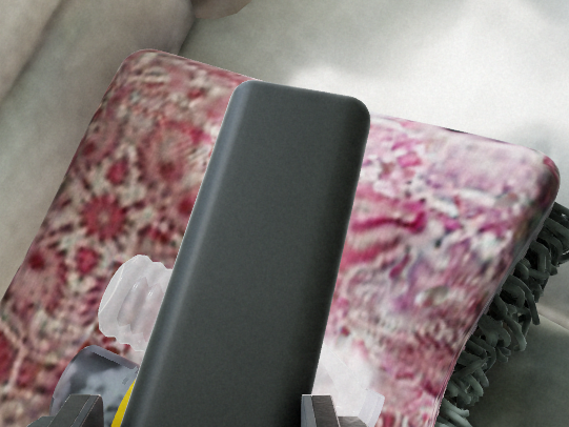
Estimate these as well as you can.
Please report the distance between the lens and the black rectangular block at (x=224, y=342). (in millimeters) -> 158 mm
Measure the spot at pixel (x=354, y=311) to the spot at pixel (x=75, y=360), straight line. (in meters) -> 0.191 m
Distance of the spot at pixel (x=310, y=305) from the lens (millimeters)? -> 163 mm
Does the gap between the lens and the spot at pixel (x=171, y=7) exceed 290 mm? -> Yes
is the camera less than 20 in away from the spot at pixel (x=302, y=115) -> Yes
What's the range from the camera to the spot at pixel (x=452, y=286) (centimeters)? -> 46.6 cm
